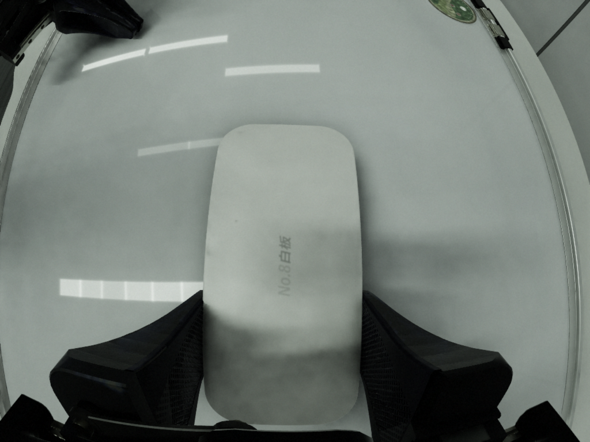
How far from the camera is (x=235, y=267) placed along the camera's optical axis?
10.2 cm

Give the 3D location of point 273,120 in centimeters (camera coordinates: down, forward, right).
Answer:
(-5.6, 15.3, -1.2)

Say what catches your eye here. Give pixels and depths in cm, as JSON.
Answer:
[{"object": "white eraser", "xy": [272, 182], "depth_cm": 11.3}]

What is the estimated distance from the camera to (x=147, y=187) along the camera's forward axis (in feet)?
0.470

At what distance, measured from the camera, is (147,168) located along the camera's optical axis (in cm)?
14.6

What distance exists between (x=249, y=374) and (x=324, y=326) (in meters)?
0.033

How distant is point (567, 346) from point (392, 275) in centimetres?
16.0

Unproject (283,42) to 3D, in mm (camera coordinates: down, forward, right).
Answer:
(-119, 167, -7)

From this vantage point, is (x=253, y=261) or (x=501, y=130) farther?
(x=501, y=130)

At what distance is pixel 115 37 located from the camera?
16.8cm

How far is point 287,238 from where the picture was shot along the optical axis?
105 millimetres

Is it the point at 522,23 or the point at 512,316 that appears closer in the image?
the point at 512,316

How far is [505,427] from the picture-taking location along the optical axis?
0.116 metres

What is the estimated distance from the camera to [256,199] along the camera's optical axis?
110 mm

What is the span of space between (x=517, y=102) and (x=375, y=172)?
150 mm

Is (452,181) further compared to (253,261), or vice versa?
(452,181)

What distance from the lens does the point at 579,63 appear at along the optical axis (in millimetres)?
165
